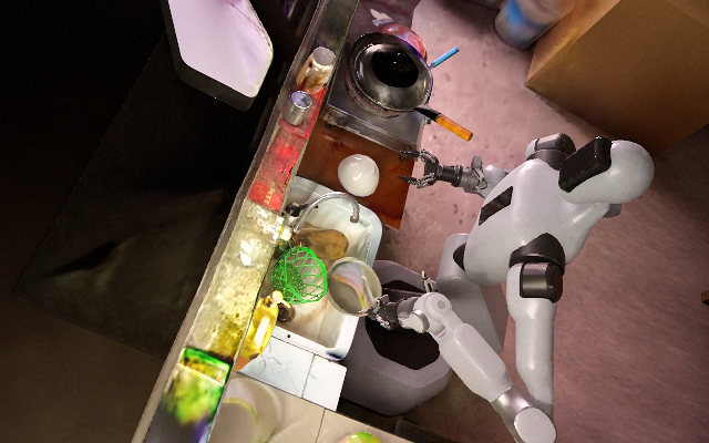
(1) Please work out how wide the wok lid at x=389, y=68 is. Roughly is fine.
Solution: 0.3 m, roughly.
(2) Who's closer to the camera, the green plastic basket at x=279, y=288 or the wok at x=444, y=121?
Solution: The green plastic basket, it seems.
(3) How much distance separates the camera from the wok lid at x=389, y=68? Roughly is fine.
Solution: About 2.2 m.
(4) Could a parallel gripper set to 0.31 m close around the white bowl at x=351, y=167? Reply YES or NO.
Solution: YES
